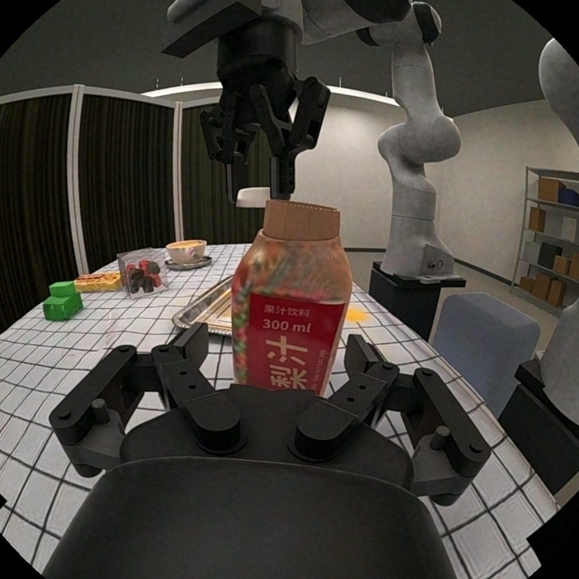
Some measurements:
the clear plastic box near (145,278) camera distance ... 44.8 cm
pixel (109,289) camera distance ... 47.4 cm
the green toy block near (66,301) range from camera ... 33.4 cm
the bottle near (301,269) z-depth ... 10.6 cm
